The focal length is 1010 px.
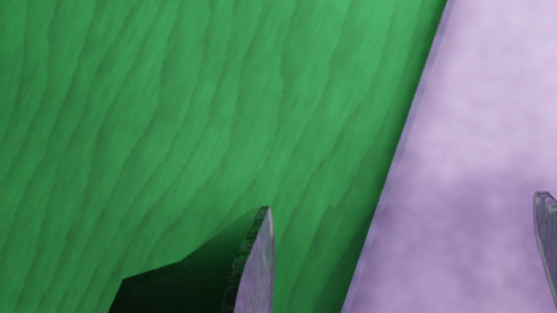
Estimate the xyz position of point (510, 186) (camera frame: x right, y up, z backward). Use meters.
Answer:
(0.035, -0.005, -0.151)

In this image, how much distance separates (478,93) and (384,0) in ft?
0.074

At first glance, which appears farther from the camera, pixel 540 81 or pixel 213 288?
pixel 540 81

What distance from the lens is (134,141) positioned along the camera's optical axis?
0.540ft

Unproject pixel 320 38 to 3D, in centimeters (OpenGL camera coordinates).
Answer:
(0.7, 1.9, -16.3)

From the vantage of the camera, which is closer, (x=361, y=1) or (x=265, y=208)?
(x=265, y=208)

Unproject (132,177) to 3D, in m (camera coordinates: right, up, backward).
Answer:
(-0.023, -0.003, -0.164)

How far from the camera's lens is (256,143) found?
162 millimetres

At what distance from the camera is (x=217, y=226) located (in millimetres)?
162

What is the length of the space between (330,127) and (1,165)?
0.054 meters

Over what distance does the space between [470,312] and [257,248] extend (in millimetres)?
47

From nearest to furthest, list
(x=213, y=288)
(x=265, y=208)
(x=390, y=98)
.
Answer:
(x=213, y=288) → (x=265, y=208) → (x=390, y=98)

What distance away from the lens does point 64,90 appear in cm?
16.6

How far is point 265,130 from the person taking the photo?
6.39 inches

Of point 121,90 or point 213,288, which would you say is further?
point 121,90

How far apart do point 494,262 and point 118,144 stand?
2.45 inches

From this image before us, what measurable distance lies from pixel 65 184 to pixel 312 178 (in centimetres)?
4.0

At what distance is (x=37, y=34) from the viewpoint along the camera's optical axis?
0.550ft

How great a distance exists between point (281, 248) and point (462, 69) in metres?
0.040

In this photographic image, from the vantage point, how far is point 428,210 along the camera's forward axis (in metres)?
0.153

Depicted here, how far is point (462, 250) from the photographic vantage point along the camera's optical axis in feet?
0.499

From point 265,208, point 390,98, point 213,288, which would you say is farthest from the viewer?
point 390,98

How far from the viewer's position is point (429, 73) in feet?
0.503
